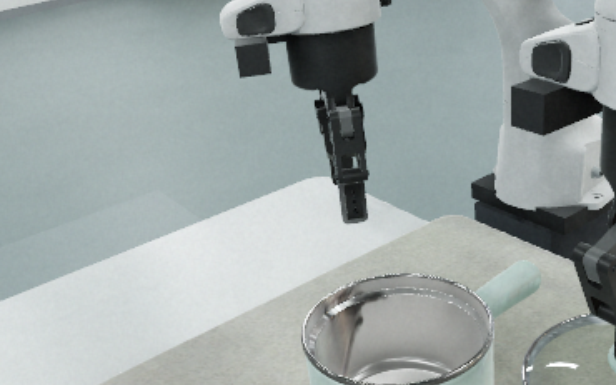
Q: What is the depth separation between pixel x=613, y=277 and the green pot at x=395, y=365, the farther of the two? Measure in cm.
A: 32.4 cm.
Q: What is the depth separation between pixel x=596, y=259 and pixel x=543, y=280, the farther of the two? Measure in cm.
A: 43.5 cm.
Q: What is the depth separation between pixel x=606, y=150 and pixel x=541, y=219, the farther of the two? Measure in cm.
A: 62.4 cm.
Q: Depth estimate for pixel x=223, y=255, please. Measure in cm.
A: 109.1 cm.
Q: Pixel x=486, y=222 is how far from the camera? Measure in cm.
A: 113.5 cm.
